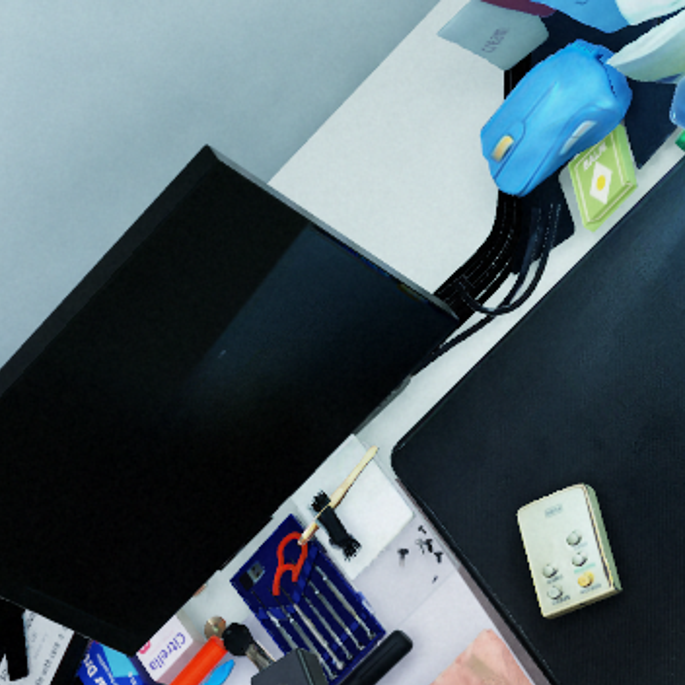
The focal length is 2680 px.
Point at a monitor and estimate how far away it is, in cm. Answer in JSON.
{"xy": [197, 384], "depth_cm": 172.5}
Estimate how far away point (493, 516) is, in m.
1.793
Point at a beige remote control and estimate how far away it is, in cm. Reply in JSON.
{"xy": [567, 545], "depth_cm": 173.7}
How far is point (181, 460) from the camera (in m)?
1.763
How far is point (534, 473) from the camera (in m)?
1.781
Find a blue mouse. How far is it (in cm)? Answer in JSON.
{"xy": [576, 74], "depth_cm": 178.4}
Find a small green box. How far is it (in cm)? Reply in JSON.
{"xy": [598, 174], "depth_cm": 179.4}
